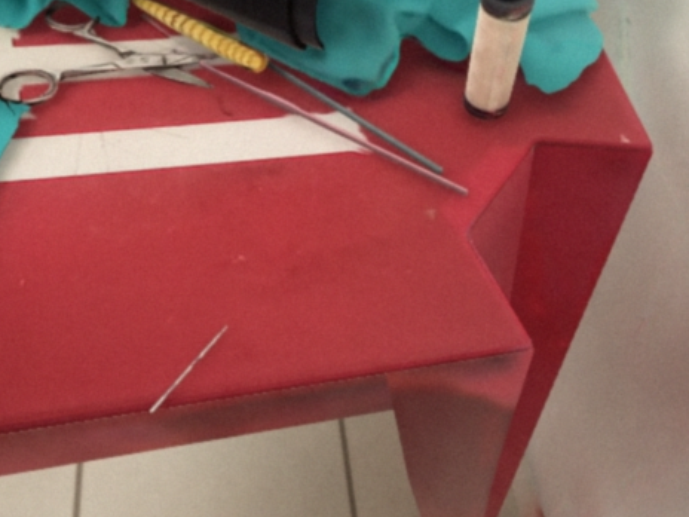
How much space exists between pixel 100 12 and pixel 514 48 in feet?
0.62

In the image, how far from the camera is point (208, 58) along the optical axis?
11.57 inches

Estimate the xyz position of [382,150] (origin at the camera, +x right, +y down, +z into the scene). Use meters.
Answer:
(0.016, -0.044, 0.263)

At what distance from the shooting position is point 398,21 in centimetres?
27.6

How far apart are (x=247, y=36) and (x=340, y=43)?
2.01 inches

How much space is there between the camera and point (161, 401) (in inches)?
8.30

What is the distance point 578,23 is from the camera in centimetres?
29.7

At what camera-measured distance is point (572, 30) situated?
29.4 cm

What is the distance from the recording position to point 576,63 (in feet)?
0.91

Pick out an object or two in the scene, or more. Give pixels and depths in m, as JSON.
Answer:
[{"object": "dark grey crochet hook", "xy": [422, 159], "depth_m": 0.261}, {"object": "cream thread spool", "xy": [487, 69], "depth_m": 0.251}, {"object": "silver scissors", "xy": [170, 70], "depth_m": 0.292}, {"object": "pink crochet hook", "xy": [250, 88], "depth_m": 0.283}]

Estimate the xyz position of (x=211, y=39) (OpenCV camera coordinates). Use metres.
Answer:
(-0.056, -0.095, 0.288)

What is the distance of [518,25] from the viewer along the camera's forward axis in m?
0.23

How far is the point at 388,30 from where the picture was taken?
27.5 cm
